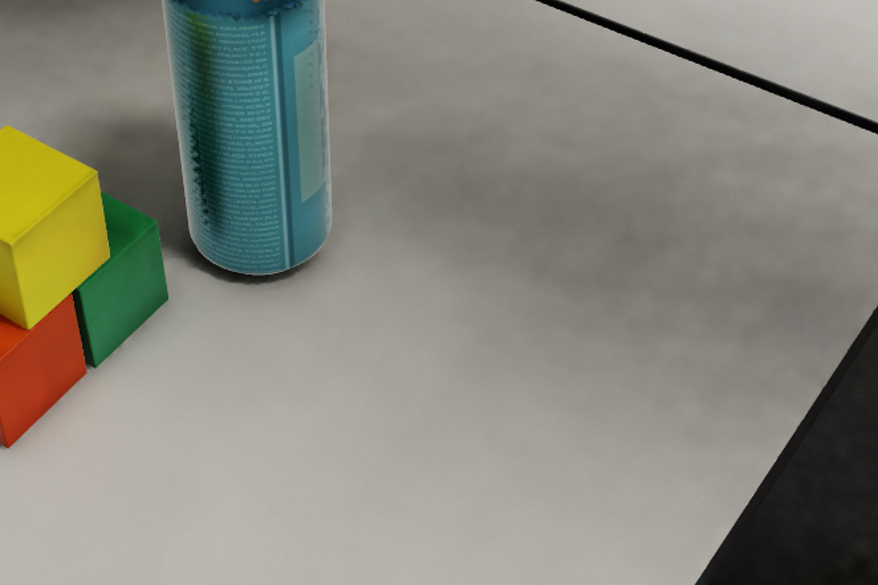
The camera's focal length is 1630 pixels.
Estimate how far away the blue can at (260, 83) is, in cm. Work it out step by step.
Physical size ≈ 6.4 cm
Opposite edges: (172, 87), (327, 81)
Size in the image = √((327 − 172)² + (87 − 81)²) = 155 px
Distance from the camera = focal length × physical size ÷ size in the image = 1630 × 6.4 ÷ 155 = 67.3 cm
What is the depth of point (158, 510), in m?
0.638
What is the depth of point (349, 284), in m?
0.722
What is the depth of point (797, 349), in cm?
68.4
